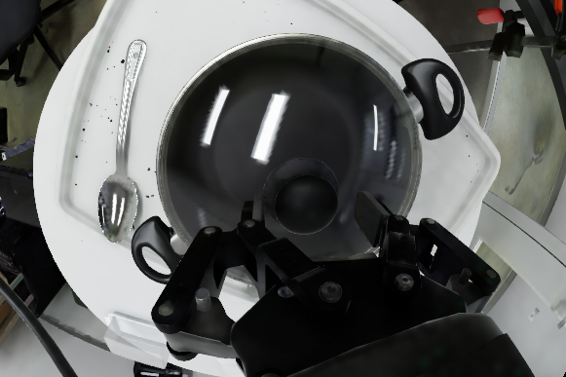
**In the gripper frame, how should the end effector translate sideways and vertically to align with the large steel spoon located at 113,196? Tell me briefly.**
You'd move 10.0 inches to the left and 2.4 inches down.

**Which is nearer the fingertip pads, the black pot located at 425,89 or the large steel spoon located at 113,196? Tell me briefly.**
the black pot

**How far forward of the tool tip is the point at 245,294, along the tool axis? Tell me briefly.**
Approx. 5.2 inches.

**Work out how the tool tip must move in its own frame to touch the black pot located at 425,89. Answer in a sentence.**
You'd move 4.5 inches to the right, 3.4 inches up and 1.9 inches forward.

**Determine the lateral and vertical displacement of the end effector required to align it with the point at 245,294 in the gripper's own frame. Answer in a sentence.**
The gripper should go 2.5 inches to the left and 9.3 inches down.

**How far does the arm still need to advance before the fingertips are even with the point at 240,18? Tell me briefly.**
Looks like 5.8 inches.

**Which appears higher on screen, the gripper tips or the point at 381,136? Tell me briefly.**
In the image, the point at 381,136 appears higher than the gripper tips.

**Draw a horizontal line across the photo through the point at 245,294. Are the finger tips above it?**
Yes.

